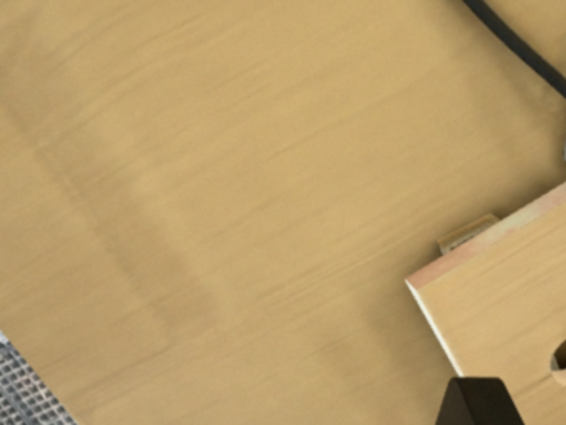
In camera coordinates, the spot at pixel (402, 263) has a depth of 35 centimetres.
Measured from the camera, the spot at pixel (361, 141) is 32 centimetres away.
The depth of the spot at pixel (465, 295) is 32 centimetres.
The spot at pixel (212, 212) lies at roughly 32 centimetres from the camera.
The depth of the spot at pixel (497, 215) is 34 centimetres.
